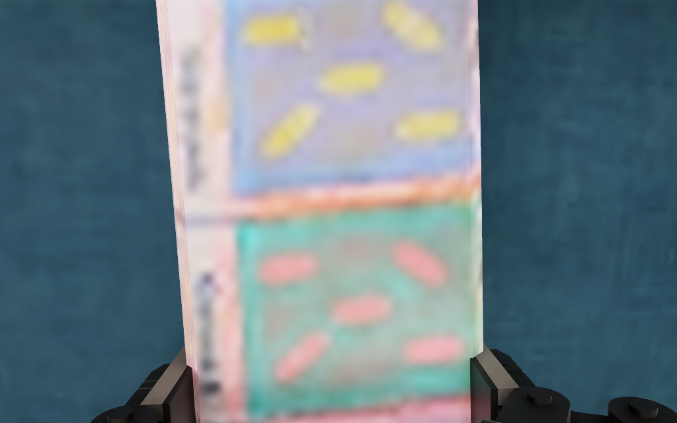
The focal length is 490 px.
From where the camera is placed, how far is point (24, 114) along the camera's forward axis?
0.660 ft

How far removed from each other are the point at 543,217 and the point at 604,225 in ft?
0.090

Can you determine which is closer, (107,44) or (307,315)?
(307,315)

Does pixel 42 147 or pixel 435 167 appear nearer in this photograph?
pixel 435 167

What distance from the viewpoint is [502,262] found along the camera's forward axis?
0.215 meters

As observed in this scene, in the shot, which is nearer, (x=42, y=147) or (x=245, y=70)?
(x=245, y=70)

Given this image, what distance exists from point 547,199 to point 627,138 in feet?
0.139

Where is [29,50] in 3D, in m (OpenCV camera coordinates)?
(-0.125, -0.065, 0.198)

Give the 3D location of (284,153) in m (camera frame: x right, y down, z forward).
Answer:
(-0.013, -0.014, 0.122)

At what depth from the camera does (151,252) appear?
20.9 centimetres

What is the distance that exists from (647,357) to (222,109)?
0.710 ft

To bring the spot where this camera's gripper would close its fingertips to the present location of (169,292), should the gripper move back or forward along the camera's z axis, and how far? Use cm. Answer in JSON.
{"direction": "forward", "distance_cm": 6.2}

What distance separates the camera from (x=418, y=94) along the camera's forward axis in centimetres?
12.1

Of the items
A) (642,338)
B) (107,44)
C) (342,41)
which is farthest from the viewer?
(642,338)

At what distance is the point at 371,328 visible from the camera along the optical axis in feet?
0.414

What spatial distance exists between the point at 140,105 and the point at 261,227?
0.111 m

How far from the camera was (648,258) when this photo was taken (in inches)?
8.55

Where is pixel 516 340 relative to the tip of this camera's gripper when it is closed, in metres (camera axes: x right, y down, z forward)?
(0.081, 0.010, 0.070)

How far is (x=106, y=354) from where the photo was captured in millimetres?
214

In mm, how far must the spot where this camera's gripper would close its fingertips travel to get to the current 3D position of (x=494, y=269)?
99

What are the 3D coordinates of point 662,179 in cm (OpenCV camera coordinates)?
(14.0, -1.4, 21.3)

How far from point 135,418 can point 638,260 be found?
0.210 m

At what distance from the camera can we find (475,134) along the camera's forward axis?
0.124m

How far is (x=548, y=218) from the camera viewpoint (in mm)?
213

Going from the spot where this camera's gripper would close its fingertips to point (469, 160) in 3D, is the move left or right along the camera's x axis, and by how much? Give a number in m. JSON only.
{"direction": "right", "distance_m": 0.034}

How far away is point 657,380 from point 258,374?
0.195 meters

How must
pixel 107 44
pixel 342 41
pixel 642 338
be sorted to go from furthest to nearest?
pixel 642 338 > pixel 107 44 > pixel 342 41
